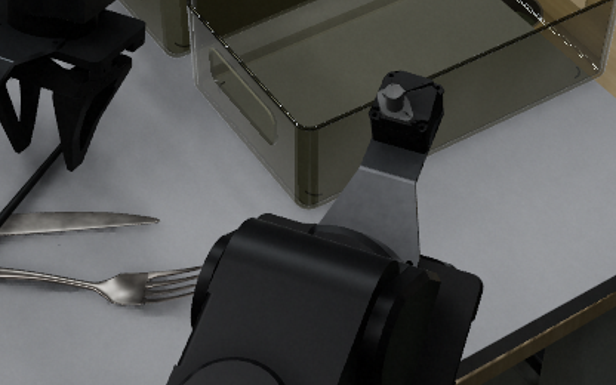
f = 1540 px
Tell me which of the silver fork @ x=135, y=289 and the smoky clear plastic bin @ x=322, y=34 sits nearer to the lens. Answer in a sentence.
The silver fork is closer.
whether point x=397, y=372 is farther from the viewer than point x=493, y=354
No
Point x=65, y=45 or point x=397, y=131, farther from camera? Answer in a sentence.
Point x=65, y=45, it's more distant.
distance camera point x=367, y=248
Answer in a sentence.
It's 605 mm away.
Measure how far point x=493, y=354 and the silver fork @ x=135, y=289 are from each other. Answer in a sentence.
The distance is about 221 mm.
Could you estimate how far point x=206, y=276 is from the camera? Tell me briefly.
568 mm, roughly.
